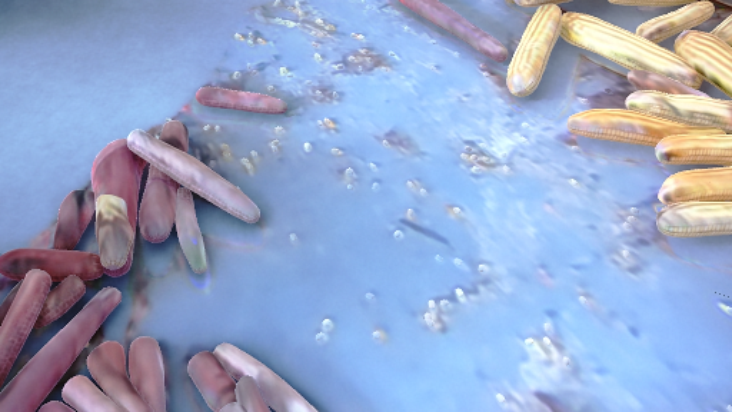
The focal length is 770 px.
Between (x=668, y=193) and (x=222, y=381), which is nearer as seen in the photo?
(x=222, y=381)

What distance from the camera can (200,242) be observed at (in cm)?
82.0

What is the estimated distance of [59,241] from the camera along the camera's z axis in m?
0.806

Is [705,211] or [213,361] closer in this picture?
[213,361]

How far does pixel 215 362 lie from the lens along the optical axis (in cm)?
73.3

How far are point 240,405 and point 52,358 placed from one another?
0.188 m

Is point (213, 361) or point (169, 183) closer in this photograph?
point (213, 361)

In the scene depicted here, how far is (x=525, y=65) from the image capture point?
986 millimetres

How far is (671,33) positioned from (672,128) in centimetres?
19.7

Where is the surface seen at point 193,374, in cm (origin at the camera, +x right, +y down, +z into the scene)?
(-16.4, 16.0, 72.8)

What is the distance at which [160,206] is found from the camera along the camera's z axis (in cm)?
82.3

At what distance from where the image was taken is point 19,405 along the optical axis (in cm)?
68.7

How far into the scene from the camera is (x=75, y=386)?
705mm

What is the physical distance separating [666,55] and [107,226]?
29.23 inches

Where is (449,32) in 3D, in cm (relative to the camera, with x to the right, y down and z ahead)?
(11.7, -24.3, 107.1)

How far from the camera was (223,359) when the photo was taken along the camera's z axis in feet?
2.417

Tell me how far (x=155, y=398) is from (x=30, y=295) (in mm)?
160
